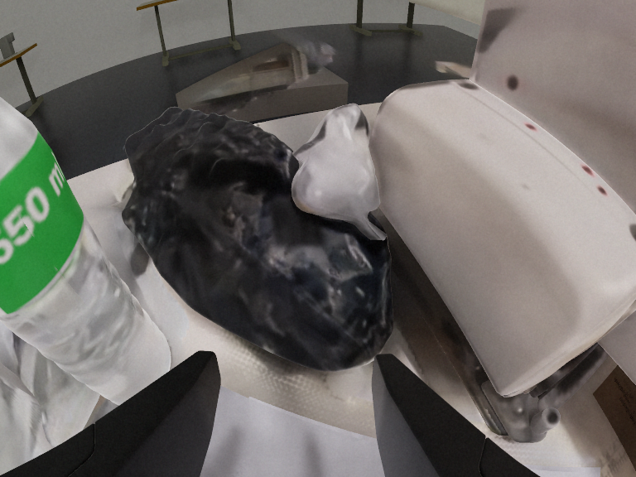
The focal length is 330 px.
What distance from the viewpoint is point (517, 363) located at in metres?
0.118

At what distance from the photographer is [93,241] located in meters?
0.123

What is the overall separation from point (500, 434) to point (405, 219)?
154 mm

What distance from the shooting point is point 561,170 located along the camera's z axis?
0.391 feet

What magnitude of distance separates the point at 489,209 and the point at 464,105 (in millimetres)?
67

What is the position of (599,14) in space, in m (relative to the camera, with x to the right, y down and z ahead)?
(0.128, -0.102, 0.086)

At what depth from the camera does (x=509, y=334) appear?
0.123 metres

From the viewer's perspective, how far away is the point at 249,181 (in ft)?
0.694

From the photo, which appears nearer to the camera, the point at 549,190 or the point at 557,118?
the point at 549,190

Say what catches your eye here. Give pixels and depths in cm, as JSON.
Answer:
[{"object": "black plastic bag", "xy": [219, 203], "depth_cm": 20.8}]

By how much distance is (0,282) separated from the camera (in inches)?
2.96

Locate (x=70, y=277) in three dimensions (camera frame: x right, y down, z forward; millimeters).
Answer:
(-98, 15, 104)

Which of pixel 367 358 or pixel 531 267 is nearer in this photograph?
pixel 531 267

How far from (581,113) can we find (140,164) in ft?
1.040

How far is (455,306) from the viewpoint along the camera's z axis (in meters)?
0.157

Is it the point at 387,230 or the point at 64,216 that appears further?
the point at 387,230

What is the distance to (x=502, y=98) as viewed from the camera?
6.51 inches

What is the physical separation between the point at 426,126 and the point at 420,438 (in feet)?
0.493
